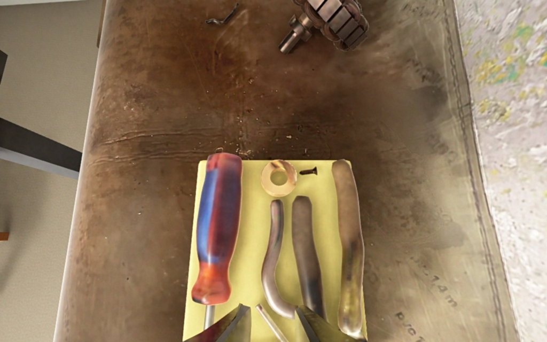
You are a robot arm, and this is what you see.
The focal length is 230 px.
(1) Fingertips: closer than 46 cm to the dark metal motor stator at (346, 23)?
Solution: yes
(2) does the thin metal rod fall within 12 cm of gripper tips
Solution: yes
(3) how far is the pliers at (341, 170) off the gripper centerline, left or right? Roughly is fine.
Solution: 5 cm to the right
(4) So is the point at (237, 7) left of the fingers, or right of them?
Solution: left
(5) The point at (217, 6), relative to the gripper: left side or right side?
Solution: left
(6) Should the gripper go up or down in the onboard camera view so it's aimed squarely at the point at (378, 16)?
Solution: up
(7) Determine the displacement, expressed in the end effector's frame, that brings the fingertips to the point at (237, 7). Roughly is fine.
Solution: 5 cm to the left, 20 cm up and 33 cm forward
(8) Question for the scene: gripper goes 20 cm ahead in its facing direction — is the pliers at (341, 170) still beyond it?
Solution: no
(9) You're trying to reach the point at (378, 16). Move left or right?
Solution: right
